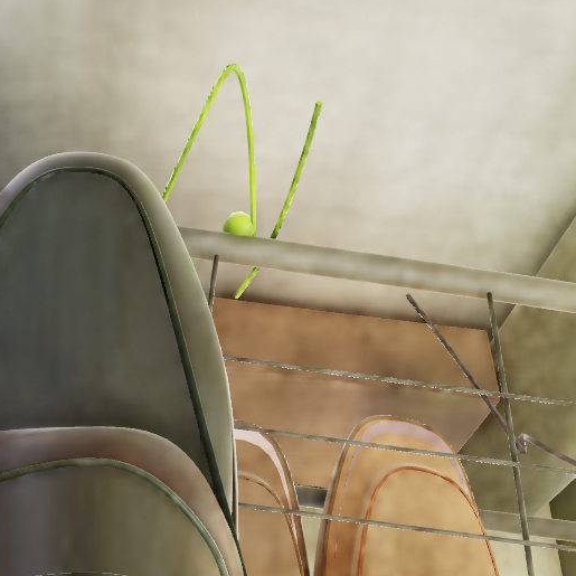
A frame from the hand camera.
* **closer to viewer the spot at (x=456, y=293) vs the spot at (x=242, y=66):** The spot at (x=456, y=293)
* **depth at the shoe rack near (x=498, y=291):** 0.318 m
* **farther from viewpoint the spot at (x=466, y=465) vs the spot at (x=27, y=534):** The spot at (x=466, y=465)
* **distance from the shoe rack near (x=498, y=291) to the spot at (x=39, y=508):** 0.238 m
